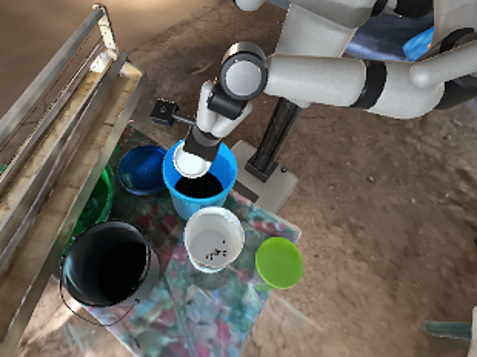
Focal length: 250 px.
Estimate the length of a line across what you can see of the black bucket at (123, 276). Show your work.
True span ≈ 18.7 cm
Edges: (72, 237), (138, 303)
Apparent span = √((138 − 72)² + (303 − 237)²) = 93 px
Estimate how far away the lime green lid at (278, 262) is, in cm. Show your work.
True span ≈ 13.2 cm
Edges: (263, 278), (295, 246)
Apparent span = √((295 − 263)² + (278 − 246)²) = 45 px
Depth = focal length × true span / apparent span = 250 × 13.2 / 45 = 73.3 cm
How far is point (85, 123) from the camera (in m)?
0.642
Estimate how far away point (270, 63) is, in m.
0.312
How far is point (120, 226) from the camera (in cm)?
56.0
